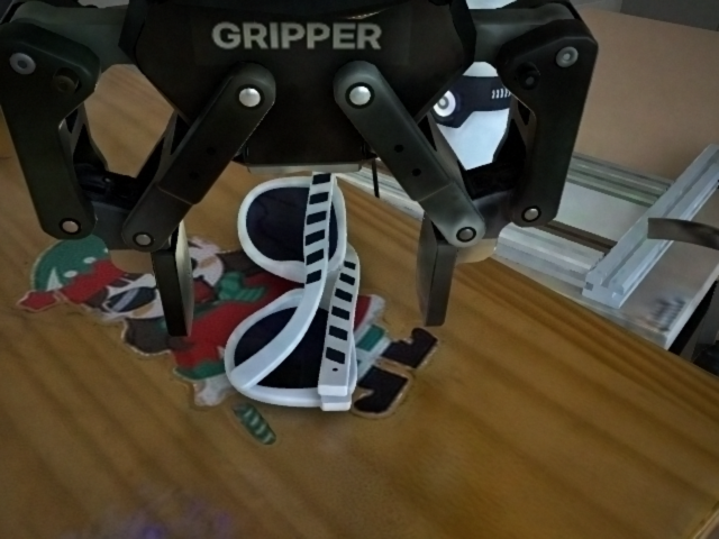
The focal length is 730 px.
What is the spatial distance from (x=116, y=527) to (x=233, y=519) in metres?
0.030

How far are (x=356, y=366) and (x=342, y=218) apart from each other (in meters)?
0.078

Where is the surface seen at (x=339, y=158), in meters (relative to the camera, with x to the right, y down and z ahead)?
(-0.005, -0.029, 0.190)

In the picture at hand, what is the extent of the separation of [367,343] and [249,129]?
0.353 ft

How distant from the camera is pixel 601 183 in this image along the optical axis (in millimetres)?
871

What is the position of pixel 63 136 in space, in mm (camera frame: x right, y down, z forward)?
(-73, -33, 179)

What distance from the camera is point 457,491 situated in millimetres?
205

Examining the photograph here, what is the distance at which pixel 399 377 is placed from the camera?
0.800ft

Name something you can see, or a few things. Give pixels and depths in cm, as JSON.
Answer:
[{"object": "white sunglasses", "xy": [292, 365], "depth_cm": 24.3}]

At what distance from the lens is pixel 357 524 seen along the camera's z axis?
0.195 metres

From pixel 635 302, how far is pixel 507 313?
1.613 feet

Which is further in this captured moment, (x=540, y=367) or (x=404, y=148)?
(x=540, y=367)

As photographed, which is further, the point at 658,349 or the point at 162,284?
the point at 658,349

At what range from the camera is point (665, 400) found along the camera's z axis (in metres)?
0.239

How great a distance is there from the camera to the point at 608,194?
0.865 metres

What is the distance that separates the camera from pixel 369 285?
28.9cm

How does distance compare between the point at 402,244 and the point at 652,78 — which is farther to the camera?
the point at 652,78

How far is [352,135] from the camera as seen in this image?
18.5 centimetres
